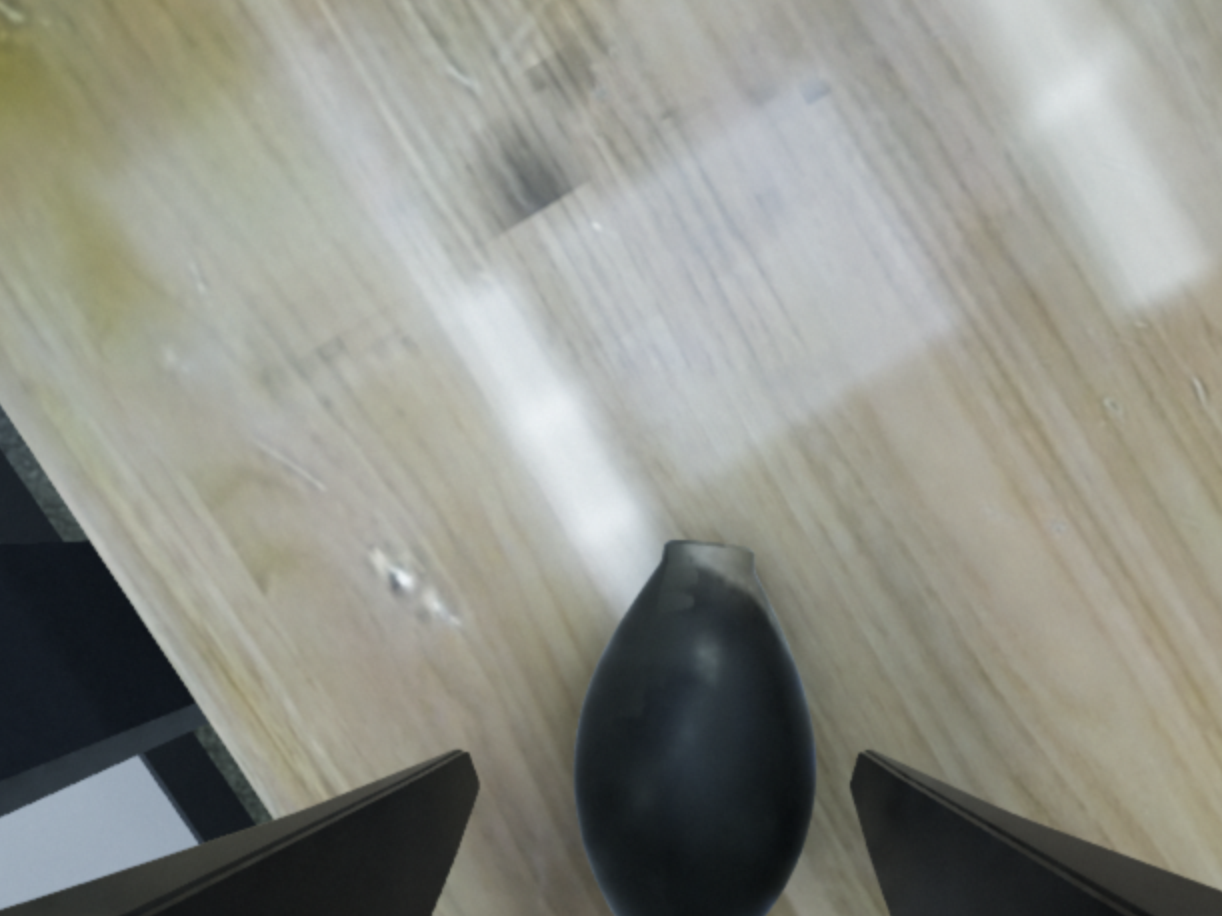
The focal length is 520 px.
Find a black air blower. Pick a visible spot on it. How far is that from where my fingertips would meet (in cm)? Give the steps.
Where the fingertips would meet: at (664, 766), depth ≈ 10.3 cm
Black air blower: at (701, 759), depth ≈ 9.1 cm
Ahead = object depth - fingertip depth = 9.1 - 10.3 = -1.2 cm
Right of the fingertips ≈ 0.7 cm
Down from the fingertips ≈ -0.6 cm
Total distance = √(ahead² + right² + down²) = √((-1.2)² + 0.7² + (-0.6)²) = 1.5 cm
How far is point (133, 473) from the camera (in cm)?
13.7
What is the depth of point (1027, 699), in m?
0.146
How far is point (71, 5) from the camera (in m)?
0.132
